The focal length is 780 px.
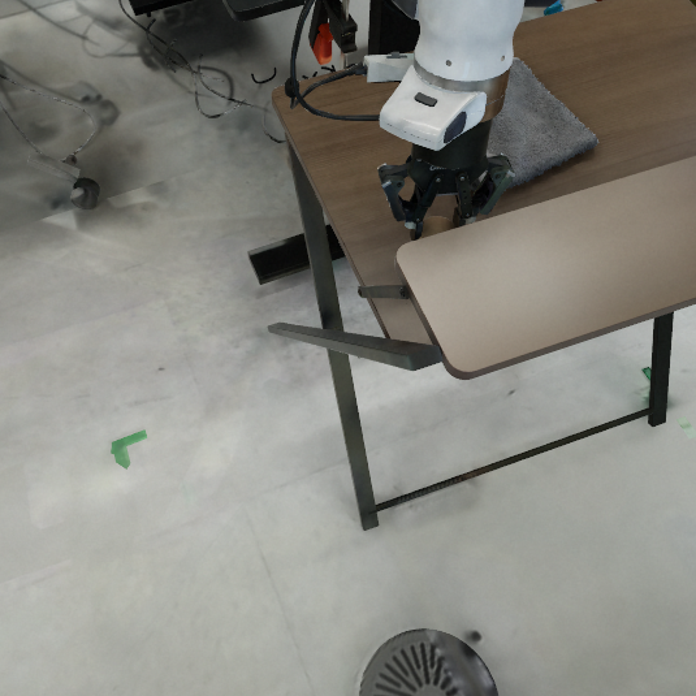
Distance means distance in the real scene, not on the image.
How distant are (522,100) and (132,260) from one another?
105.0 cm

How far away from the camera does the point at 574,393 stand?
5.313ft

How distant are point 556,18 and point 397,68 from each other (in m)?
0.471

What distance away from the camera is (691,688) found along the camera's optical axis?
1353 mm

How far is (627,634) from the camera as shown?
1.392 meters

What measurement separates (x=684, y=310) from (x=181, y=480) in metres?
1.115

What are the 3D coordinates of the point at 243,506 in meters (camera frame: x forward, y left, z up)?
(1.485, 0.198, -0.300)

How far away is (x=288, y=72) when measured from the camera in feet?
6.855

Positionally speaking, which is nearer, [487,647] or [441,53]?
[441,53]

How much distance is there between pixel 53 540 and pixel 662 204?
3.906ft

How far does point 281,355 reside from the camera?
1.649 metres

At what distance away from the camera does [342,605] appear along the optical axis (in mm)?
1401

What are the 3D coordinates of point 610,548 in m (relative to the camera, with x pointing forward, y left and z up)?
(1.465, -0.471, -0.360)

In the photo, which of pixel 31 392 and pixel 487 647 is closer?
pixel 487 647

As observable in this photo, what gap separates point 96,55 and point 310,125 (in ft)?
4.570

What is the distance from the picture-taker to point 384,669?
1351mm

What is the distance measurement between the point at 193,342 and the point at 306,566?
0.532 m

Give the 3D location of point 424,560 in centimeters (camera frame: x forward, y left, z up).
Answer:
(144.5, -13.7, -38.2)

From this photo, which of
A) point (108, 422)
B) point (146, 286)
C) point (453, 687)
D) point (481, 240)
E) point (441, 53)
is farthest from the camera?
point (146, 286)

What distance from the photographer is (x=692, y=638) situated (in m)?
1.392

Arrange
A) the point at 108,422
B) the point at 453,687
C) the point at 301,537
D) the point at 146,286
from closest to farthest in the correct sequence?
1. the point at 453,687
2. the point at 301,537
3. the point at 108,422
4. the point at 146,286

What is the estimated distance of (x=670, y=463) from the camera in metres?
1.549

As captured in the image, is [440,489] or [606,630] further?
[440,489]
